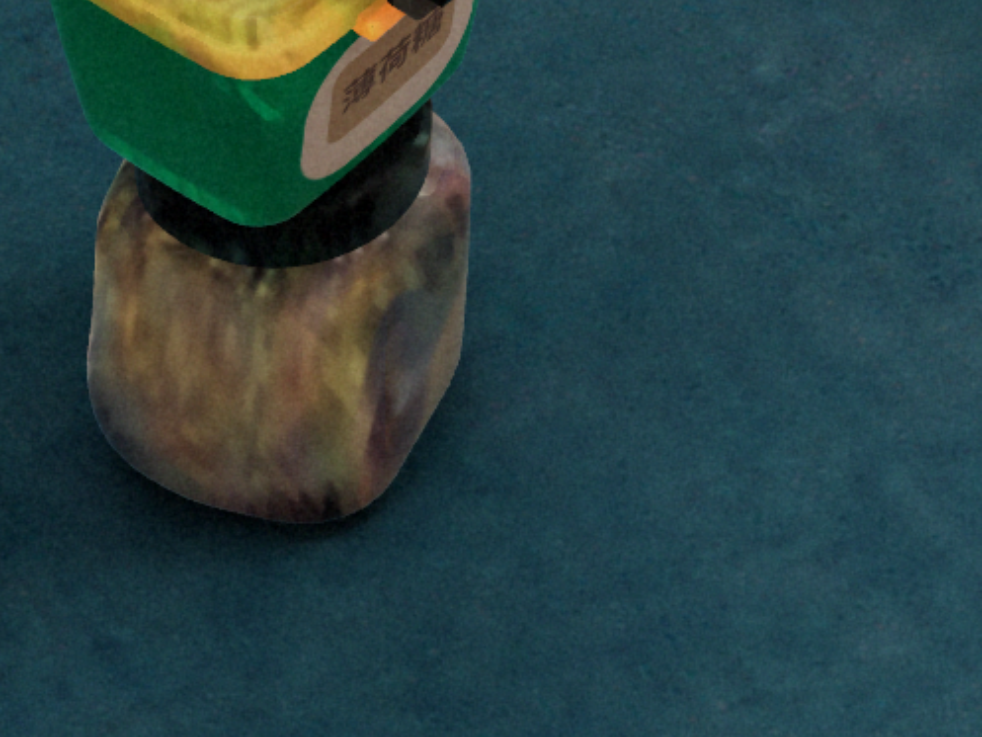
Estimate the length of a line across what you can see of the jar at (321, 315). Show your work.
Actual size ≈ 8.7 cm
Opposite edges: (92, 300), (464, 325)
Apparent size = √((464 − 92)² + (325 − 300)²) = 373 px
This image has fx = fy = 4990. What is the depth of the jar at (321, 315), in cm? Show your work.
Depth = focal length × actual size ÷ apparent size = 4990 × 8.7 ÷ 373 = 116.4 cm
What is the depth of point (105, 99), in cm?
106.6
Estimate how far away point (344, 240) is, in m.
1.09
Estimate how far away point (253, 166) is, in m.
1.05
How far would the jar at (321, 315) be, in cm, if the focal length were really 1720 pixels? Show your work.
Depth = focal length × actual size ÷ apparent size = 1720 × 8.7 ÷ 373 = 40.1 cm
